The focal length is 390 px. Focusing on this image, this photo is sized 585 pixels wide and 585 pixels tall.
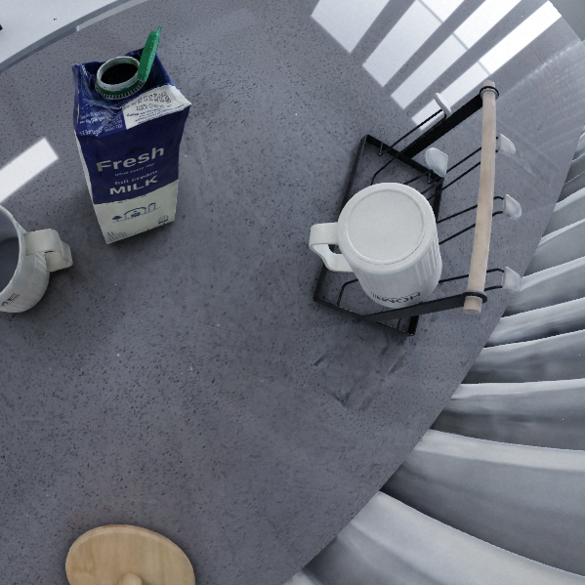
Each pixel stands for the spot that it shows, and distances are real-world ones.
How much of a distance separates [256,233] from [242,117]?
14.1cm

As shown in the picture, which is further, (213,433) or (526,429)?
(526,429)

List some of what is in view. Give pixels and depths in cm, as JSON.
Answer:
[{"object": "white ribbed mug", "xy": [378, 238], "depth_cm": 27.5}, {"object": "black wire cup rack", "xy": [485, 190], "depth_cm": 28.7}, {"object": "wooden mug tree", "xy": [110, 571], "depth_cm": 29.1}]

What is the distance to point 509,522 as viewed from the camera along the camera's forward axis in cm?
31.2

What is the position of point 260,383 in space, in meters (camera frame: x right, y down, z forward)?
(-0.032, 0.092, 0.382)

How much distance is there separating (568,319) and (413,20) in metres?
0.565

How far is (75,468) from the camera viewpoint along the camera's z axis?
309mm

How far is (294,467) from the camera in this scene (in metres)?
0.382

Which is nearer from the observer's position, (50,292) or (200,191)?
(50,292)

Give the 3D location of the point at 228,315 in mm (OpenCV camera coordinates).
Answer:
(-63, 24, 380)

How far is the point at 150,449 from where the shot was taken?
0.337m

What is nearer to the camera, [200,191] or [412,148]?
[200,191]

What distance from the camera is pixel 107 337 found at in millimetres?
337

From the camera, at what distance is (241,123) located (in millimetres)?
409

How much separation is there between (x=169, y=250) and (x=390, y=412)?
301 millimetres

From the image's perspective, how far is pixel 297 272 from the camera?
41.0 cm

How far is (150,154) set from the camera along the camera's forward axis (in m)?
0.210

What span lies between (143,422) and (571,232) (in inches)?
24.77
